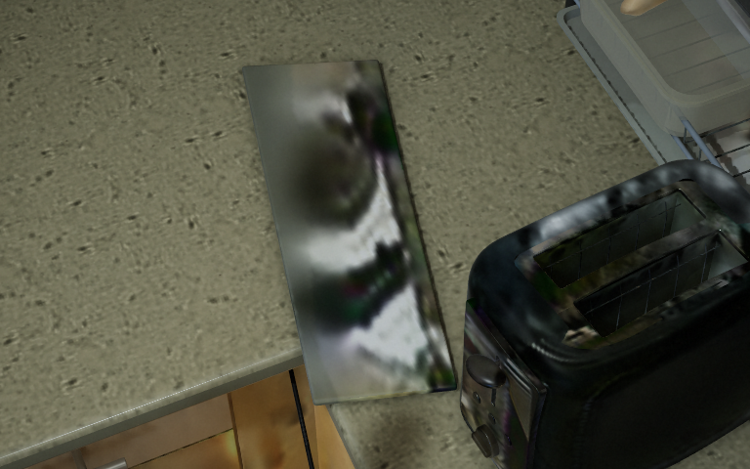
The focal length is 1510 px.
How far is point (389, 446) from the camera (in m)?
1.259
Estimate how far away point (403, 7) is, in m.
1.555
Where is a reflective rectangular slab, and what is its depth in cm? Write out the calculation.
Location: (320, 174)
Edges: (279, 243), (414, 214)
Size in pixels = √((414 - 279)² + (243 - 214)²) = 138 px
Physical size ≈ 12.7 cm
Depth = focal length · physical size / size in pixels = 1510 · 12.7 / 138 = 139.0 cm
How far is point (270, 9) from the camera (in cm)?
155.5
